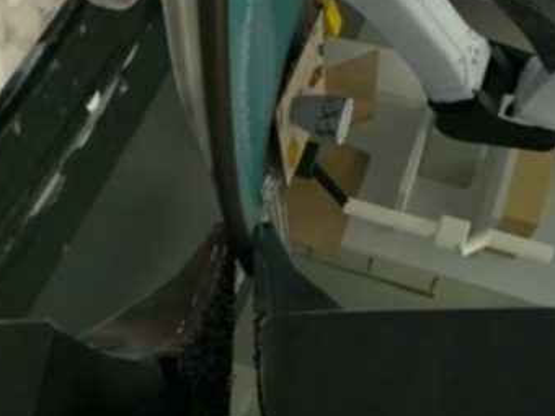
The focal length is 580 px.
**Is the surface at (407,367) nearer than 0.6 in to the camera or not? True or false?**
False.

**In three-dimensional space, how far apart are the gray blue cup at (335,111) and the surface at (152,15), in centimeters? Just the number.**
46.4

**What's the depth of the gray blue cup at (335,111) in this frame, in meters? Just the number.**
0.917

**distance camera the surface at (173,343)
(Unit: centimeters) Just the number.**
7.3

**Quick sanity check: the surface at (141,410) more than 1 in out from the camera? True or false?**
True.

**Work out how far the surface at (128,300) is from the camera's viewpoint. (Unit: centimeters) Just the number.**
58.9

